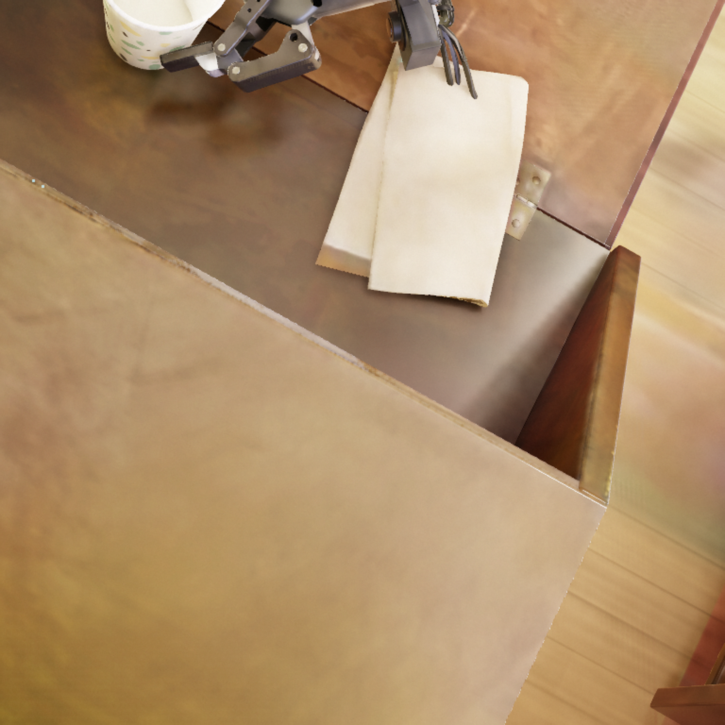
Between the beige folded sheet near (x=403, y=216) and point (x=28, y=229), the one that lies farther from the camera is the beige folded sheet near (x=403, y=216).
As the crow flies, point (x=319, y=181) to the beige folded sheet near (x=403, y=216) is 0.06 m.
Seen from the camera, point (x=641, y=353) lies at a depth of 2.19 m.
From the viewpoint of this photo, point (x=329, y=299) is 1.27 m away.
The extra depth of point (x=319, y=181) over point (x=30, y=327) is 0.32 m.
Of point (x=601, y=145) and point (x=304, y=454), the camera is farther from point (x=601, y=145).
